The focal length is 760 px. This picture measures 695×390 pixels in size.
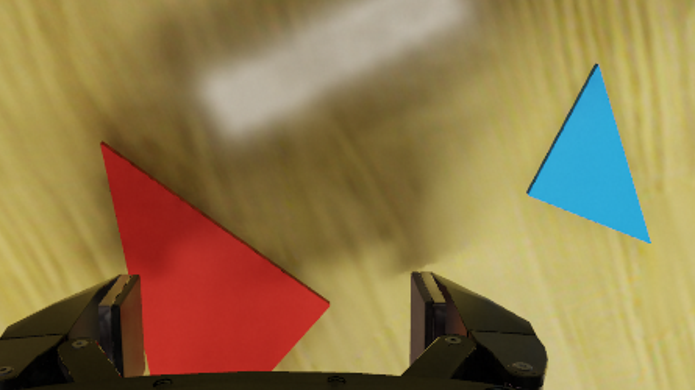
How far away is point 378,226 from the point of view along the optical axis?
9.19 inches

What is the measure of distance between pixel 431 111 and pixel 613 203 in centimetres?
6.2

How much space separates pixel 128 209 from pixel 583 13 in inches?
5.57

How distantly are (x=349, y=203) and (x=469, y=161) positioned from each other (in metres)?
0.038

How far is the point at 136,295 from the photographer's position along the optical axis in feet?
0.612

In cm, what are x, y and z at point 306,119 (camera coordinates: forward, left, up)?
(22.0, 1.2, 2.2)

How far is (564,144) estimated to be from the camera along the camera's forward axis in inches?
8.85

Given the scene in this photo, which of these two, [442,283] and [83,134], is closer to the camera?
[442,283]

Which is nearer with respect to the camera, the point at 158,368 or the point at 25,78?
the point at 25,78

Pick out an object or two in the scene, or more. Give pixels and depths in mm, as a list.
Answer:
- small blue triangle [586,145]: 225 mm

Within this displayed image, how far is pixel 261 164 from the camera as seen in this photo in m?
0.224

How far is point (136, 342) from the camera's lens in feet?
0.613

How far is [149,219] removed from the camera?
8.89 inches

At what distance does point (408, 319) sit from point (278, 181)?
2.43 inches

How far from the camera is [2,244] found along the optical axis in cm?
22.9

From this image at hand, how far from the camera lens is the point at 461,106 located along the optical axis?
22.2cm

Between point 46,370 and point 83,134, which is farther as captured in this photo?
point 83,134

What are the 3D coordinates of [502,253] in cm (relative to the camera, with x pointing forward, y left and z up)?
(23.9, -4.8, -1.8)
